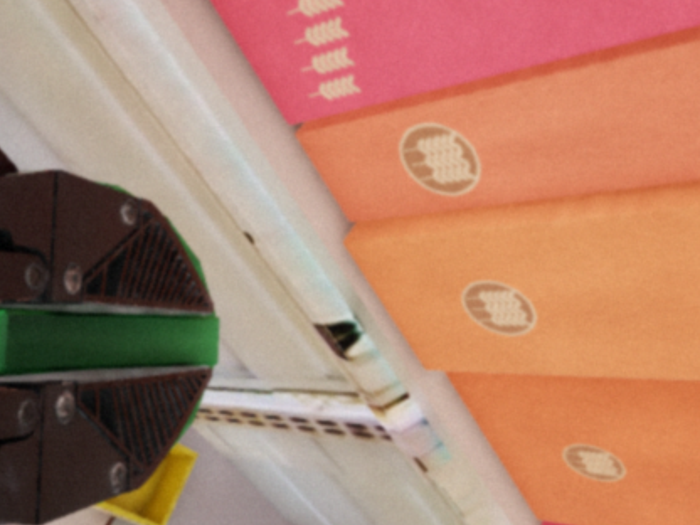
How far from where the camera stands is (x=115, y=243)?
15.1cm

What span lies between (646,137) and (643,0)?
6.5 cm

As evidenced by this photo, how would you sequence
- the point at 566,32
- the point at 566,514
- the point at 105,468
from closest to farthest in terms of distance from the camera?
the point at 105,468 < the point at 566,32 < the point at 566,514

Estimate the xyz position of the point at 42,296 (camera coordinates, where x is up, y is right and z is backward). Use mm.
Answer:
(-6, -54, -130)

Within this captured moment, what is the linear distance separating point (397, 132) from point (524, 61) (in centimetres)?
8.8

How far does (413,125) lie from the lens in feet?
1.218

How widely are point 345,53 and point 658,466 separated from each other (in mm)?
362

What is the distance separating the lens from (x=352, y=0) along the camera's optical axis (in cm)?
33.6

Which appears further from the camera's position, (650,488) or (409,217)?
(650,488)

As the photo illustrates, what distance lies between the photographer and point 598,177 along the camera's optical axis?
1.105ft

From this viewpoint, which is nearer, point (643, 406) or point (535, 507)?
point (643, 406)

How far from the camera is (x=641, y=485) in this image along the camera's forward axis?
20.03 inches

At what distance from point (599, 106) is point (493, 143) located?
61mm

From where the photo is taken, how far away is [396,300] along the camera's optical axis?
1.519 ft

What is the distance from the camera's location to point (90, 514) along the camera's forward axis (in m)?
0.522

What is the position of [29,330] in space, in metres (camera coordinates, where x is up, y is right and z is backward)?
(-0.016, -0.073, -0.168)

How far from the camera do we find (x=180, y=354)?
0.198 meters
